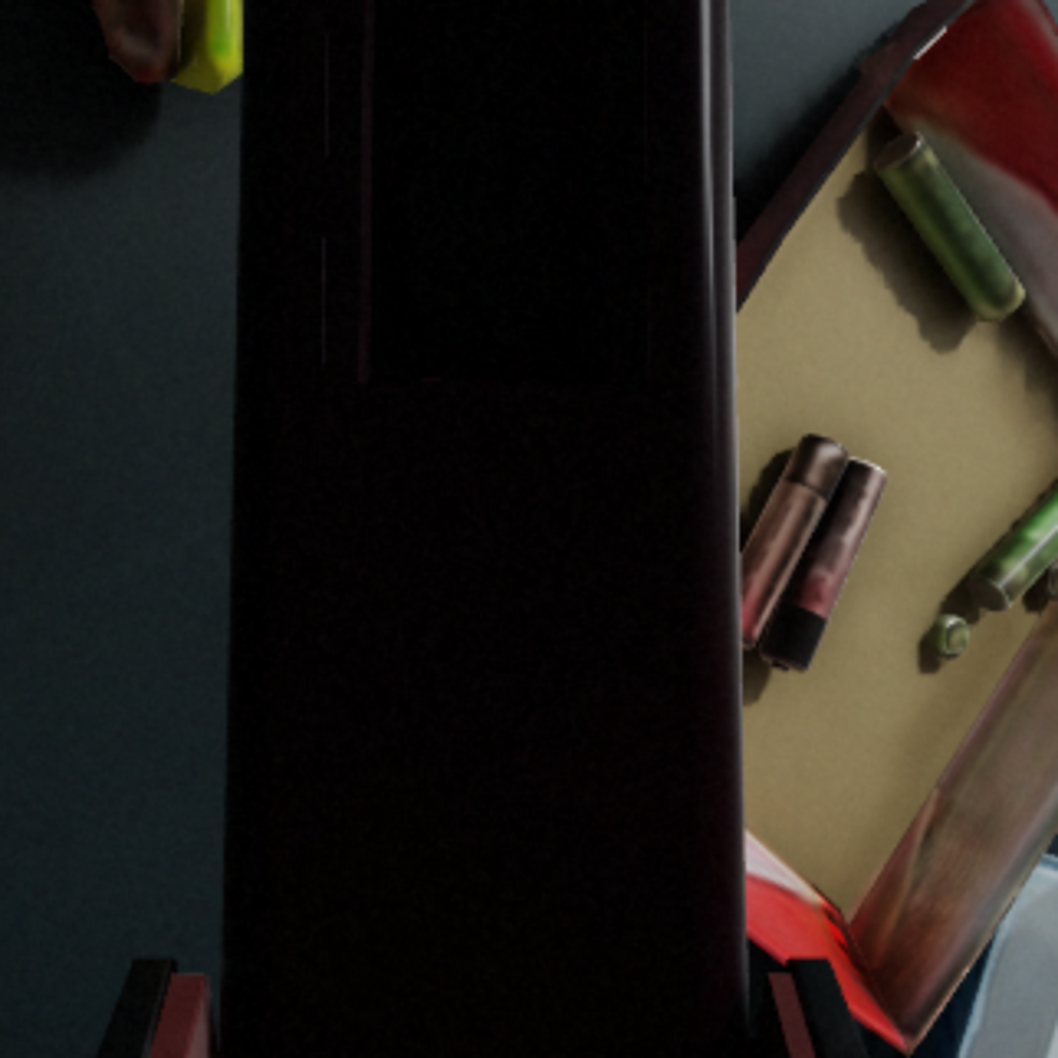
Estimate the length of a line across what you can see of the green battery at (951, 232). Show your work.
Physical size ≈ 4.4 cm
Edges: (891, 141), (1006, 315)
Size in pixels = √((1006 - 891)² + (315 - 141)²) = 209 px
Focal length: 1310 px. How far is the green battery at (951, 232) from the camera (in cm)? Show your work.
Depth = focal length × physical size / size in pixels = 1310 × 4.4 / 209 = 27.6 cm
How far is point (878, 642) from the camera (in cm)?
28.2
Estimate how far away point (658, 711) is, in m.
0.11
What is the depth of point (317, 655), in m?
0.11
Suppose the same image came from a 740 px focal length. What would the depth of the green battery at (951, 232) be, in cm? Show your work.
Depth = focal length × physical size / size in pixels = 740 × 4.4 / 209 = 15.6 cm
